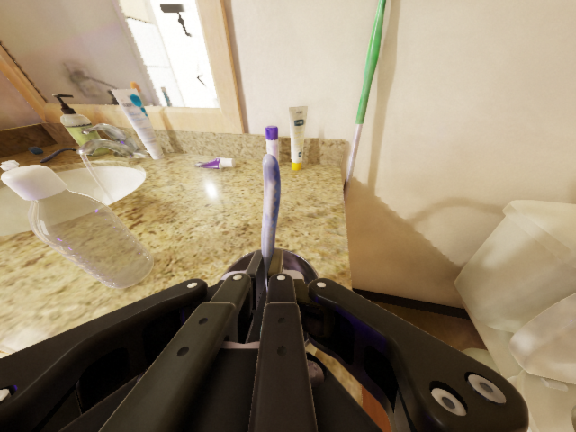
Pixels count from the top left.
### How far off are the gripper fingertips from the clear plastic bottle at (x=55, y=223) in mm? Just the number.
211

